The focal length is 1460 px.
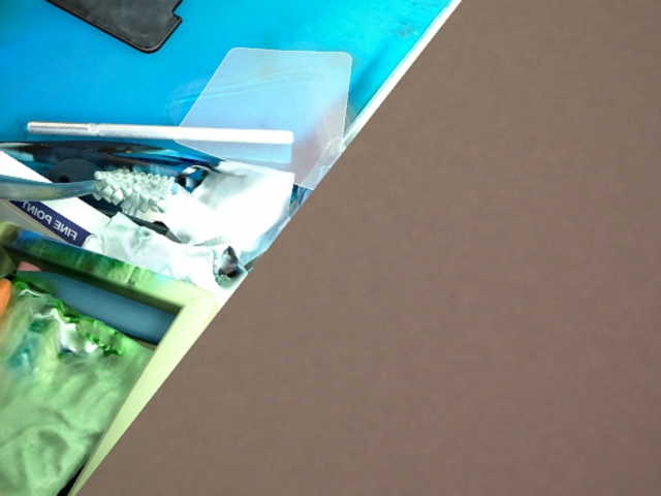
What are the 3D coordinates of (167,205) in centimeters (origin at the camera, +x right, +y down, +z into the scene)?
(-6.5, -1.7, 57.9)

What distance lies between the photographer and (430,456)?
0.27 metres

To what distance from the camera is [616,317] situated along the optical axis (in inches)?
11.11

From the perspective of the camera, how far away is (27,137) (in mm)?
630

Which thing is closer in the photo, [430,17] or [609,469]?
[609,469]

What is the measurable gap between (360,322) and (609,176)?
0.06 metres

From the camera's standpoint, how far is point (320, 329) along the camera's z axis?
278 millimetres

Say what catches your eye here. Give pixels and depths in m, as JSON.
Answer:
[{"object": "silver rod", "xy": [127, 132], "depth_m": 0.626}]

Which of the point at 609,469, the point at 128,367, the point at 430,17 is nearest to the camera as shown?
the point at 609,469

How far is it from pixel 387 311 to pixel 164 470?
0.172 ft

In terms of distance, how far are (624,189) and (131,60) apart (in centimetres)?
39.2

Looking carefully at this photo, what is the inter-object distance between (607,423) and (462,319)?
34mm

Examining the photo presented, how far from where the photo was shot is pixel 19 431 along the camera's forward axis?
0.51m

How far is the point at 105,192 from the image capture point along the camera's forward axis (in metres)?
0.58

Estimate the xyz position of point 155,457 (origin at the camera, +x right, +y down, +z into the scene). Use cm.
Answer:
(-3.2, 3.8, 26.5)

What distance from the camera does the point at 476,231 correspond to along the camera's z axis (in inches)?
11.40

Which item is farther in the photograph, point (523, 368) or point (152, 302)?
point (152, 302)

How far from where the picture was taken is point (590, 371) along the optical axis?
0.907ft
